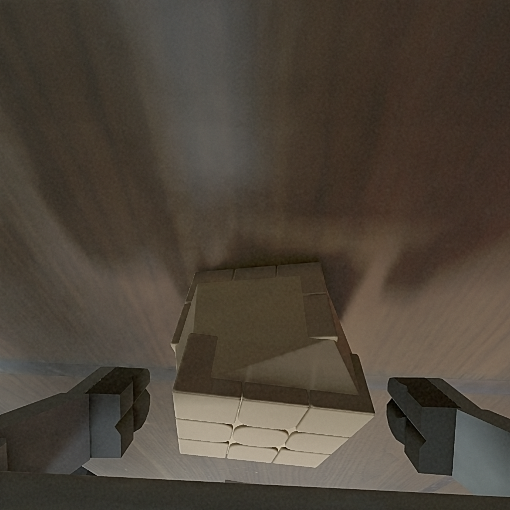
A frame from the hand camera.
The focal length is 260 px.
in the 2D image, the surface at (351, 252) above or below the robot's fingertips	above
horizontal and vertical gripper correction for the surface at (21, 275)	left by 115 mm, up by 33 mm
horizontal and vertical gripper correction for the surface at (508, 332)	right by 122 mm, up by 3 mm
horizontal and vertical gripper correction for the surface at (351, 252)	right by 34 mm, up by 45 mm
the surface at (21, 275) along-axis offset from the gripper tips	33 mm
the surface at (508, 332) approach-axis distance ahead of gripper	49 mm
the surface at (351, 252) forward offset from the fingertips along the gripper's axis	22 mm
